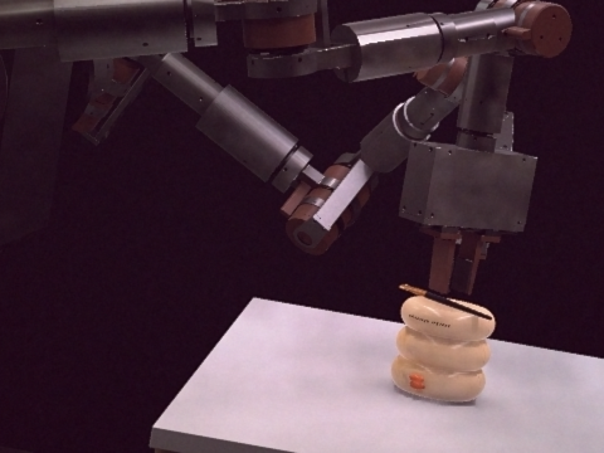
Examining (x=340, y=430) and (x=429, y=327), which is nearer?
(x=340, y=430)

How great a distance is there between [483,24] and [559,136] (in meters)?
1.338

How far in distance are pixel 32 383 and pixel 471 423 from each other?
1598 millimetres

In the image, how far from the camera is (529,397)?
2336mm

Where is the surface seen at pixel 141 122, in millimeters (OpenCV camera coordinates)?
(-268, -174, 3485)

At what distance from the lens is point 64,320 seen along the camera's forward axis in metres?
3.578

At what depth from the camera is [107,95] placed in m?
2.827

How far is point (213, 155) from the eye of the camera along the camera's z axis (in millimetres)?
3505

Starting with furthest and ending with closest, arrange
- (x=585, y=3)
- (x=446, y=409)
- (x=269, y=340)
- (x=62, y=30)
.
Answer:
(x=585, y=3), (x=269, y=340), (x=446, y=409), (x=62, y=30)

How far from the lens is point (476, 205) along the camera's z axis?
222.5cm

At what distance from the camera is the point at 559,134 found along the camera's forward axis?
3.447 m

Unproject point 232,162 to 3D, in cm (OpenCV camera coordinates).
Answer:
(-11.8, -10.7, 351.1)

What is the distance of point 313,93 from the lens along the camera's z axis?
3467 millimetres

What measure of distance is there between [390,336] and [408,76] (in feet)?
3.085

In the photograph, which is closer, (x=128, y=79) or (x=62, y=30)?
(x=62, y=30)

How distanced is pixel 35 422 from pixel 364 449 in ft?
5.757

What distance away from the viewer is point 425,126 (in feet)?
8.779
